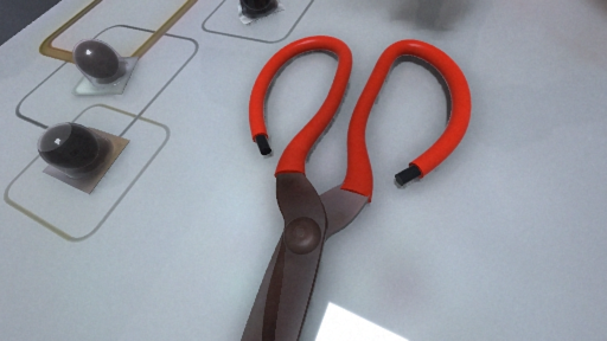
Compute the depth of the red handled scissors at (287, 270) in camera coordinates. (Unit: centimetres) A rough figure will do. 9 cm
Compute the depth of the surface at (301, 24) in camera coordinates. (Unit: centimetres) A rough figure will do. 18 cm
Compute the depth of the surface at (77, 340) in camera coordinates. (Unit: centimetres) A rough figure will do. 10 cm
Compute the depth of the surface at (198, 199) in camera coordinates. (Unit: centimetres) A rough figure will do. 12 cm
